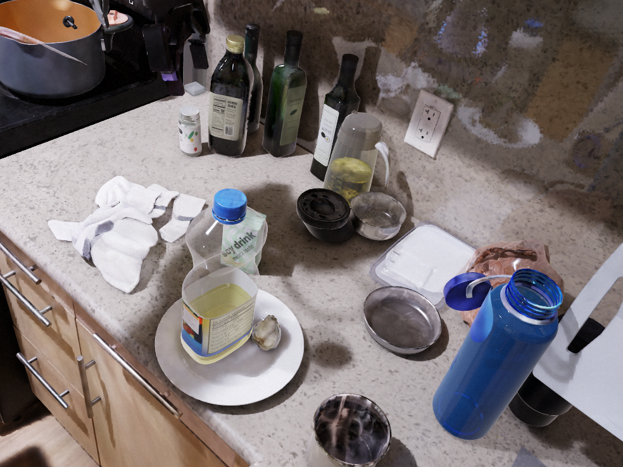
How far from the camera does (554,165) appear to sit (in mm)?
948

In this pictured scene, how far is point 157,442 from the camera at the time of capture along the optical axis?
1.068 m

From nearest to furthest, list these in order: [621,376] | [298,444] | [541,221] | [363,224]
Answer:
1. [621,376]
2. [298,444]
3. [541,221]
4. [363,224]

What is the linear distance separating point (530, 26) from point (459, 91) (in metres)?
0.159

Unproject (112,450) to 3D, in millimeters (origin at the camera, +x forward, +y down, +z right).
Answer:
(1305, 498, -457)

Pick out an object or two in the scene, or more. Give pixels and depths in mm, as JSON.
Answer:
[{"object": "metal cup", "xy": [344, 438], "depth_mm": 789}, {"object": "small steel bowl", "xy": [381, 221], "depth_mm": 1154}, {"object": "blue water bottle", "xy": [503, 358], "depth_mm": 689}, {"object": "black round container", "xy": [325, 209], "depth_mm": 1073}]

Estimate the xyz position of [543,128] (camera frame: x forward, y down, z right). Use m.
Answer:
(0.931, -0.172, 0.379)

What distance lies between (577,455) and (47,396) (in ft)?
4.109

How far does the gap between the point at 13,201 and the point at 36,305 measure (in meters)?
0.262

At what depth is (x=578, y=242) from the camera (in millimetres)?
983

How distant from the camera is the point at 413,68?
1.027 meters

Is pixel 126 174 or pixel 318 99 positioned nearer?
pixel 126 174

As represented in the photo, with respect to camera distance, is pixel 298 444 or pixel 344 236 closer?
pixel 298 444

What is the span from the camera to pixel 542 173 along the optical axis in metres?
0.967

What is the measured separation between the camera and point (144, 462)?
1183mm

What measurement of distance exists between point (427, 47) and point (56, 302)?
83.5 cm

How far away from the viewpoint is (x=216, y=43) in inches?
52.28

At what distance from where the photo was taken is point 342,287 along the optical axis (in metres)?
1.002
